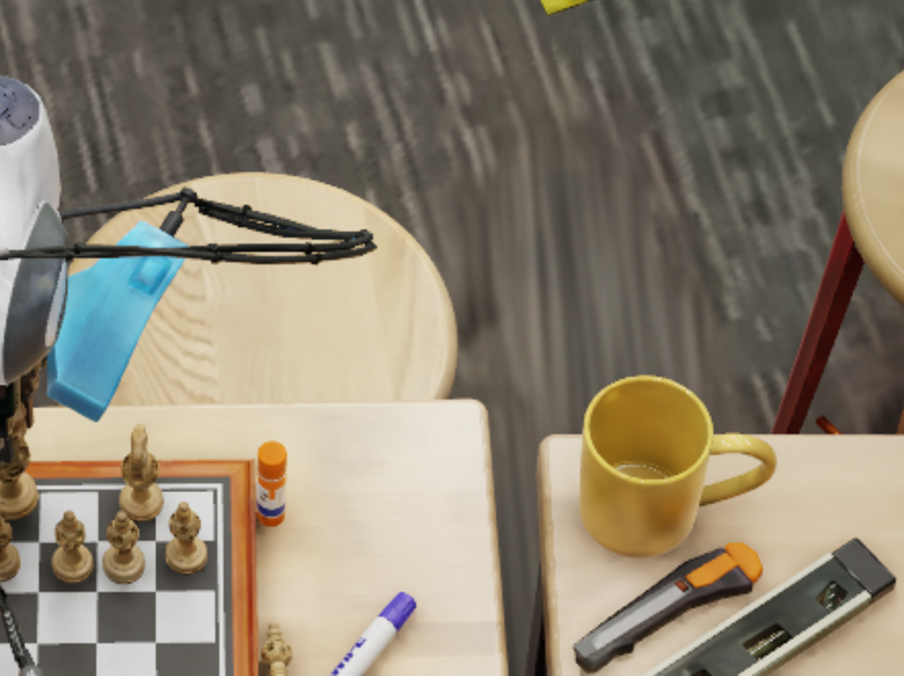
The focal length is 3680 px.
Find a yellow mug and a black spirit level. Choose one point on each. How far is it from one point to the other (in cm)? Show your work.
Yellow mug: at (650, 468), depth ≈ 255.1 cm
Black spirit level: at (796, 597), depth ≈ 247.7 cm
Gap in the image plane ≈ 12.0 cm
Depth gap = 255.1 - 247.7 = 7.4 cm
Distance = √(gap in the image plane² + depth gap²) = √(12.0² + 7.4²) = 14.1 cm
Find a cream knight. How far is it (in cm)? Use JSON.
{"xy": [132, 498], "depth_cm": 251.0}
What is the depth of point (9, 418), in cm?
238.6
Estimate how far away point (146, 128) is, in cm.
398.9
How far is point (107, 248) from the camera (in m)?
2.12
